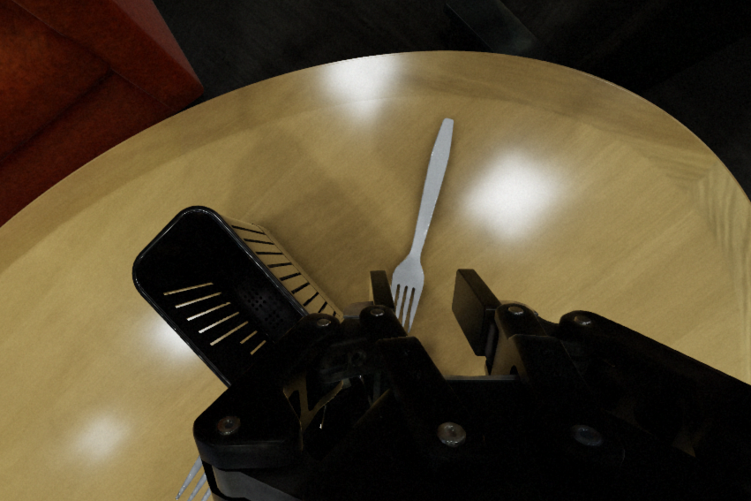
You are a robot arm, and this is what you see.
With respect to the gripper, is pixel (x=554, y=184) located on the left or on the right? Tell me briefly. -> Right, that's it.
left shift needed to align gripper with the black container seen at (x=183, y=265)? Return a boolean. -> true
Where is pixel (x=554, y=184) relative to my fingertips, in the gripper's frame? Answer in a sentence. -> In the gripper frame, the offset from the fingertips to pixel (x=554, y=184) is 122 mm to the right, 23 mm up and 135 mm forward.
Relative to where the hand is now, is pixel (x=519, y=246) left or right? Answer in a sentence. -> I'm going with right.
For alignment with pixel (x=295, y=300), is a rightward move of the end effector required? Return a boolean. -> false
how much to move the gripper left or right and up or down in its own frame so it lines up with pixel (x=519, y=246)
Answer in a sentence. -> The in-plane displacement from the gripper axis to pixel (x=519, y=246) amounts to 101 mm to the right and 22 mm down.
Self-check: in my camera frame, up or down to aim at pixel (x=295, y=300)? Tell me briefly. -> Down in the wrist-cam view.
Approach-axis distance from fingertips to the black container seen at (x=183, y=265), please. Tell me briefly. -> 73 mm ahead.
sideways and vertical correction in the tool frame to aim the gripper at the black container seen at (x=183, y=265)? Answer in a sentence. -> Move 143 mm to the left and 21 mm down.
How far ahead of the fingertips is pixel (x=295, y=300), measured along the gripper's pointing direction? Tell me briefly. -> Pixel (x=295, y=300): 17 mm.
